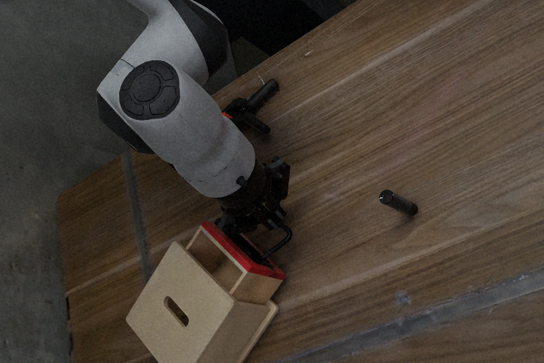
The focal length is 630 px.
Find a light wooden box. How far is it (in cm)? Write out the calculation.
Pixel: (198, 327)
Opposite edges: (164, 256), (266, 327)
Size in the image = √((266 − 164)² + (327 − 256)²) = 124 px
Physical size ≈ 18.2 cm
Depth = focal length × physical size / size in the image = 630 × 18.2 / 124 = 92.5 cm
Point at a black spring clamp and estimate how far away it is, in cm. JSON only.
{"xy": [247, 112], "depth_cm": 99.9}
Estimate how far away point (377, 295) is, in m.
0.82
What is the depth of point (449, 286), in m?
0.76
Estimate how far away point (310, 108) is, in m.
0.95
